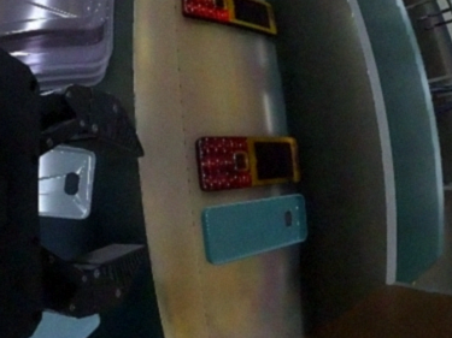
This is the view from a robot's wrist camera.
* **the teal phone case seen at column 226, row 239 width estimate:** 6 cm.
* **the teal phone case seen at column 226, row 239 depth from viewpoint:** 29 cm.
